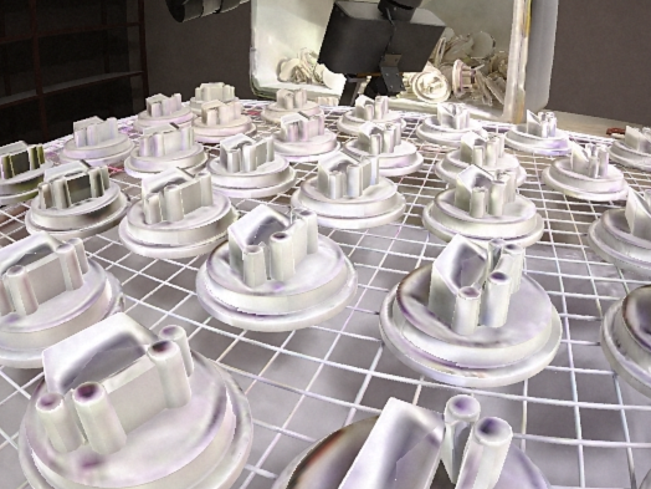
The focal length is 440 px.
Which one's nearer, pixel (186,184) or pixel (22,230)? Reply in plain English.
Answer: Should be pixel (186,184).
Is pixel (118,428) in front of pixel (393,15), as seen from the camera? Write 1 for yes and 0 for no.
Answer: 1
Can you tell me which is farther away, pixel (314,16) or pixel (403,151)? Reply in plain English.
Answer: Pixel (314,16) is further.
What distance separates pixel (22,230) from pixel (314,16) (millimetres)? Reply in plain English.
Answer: I get 880 millimeters.
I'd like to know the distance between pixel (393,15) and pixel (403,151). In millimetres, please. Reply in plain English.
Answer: Just about 217 millimeters.
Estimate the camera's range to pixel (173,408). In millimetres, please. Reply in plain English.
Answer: It's roughly 101 millimeters from the lens.
